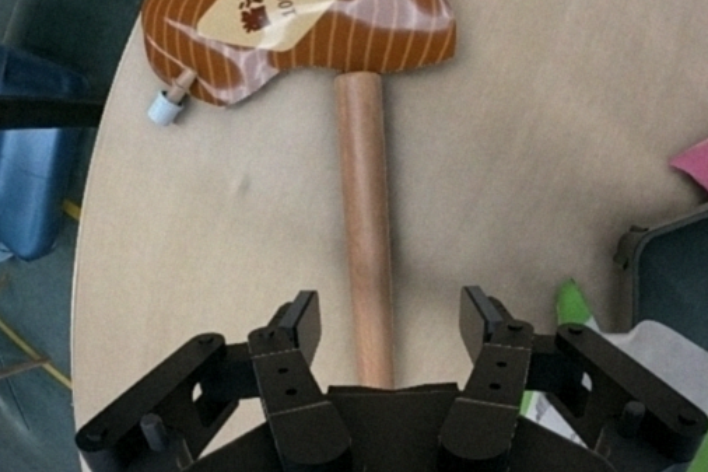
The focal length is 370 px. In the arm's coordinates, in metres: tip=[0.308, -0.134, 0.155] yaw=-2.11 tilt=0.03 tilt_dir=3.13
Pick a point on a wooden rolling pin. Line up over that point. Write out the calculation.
Wooden rolling pin: pixel (356, 193)
Going straight down, the gripper lands at: (386, 265)
Offset right in the picture ~ -0.015 m
Offset up in the picture ~ 0.041 m
Picture right, in the arm's axes = (cos(yaw), sin(yaw)) = (cos(-2.11), sin(-2.11)) = (-0.513, -0.858)
Picture up, in the arm's axes = (-sin(yaw), cos(yaw)) = (0.858, -0.513)
Move = offset right * picture right + offset up * picture up = -0.015 * (-0.513, -0.858) + 0.041 * (0.858, -0.513) = (0.043, -0.008) m
Target = tip + move = (0.308, -0.134) + (0.043, -0.008) = (0.351, -0.142) m
Distance to move = sqrt(0.043**2 + (-0.008)**2) = 0.044 m
Already lined up (within 0.02 m)? 0.044 >= 0.02, so no
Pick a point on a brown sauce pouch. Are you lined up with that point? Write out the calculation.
Brown sauce pouch: pixel (238, 38)
Going straight down, the gripper lands at: (386, 265)
Offset right in the picture ~ -0.081 m
Offset up in the picture ~ 0.135 m
Picture right, in the arm's axes = (cos(yaw), sin(yaw)) = (cos(-2.11), sin(-2.11)) = (-0.513, -0.858)
Picture up, in the arm's axes = (-sin(yaw), cos(yaw)) = (0.858, -0.513)
Move = offset right * picture right + offset up * picture up = -0.081 * (-0.513, -0.858) + 0.135 * (0.858, -0.513) = (0.157, 0.000) m
Target = tip + move = (0.308, -0.134) + (0.157, 0.000) = (0.465, -0.134) m
Distance to move = sqrt(0.157**2 + 0.000**2) = 0.157 m
Lined up (within 0.02 m)? 0.157 >= 0.02, so no
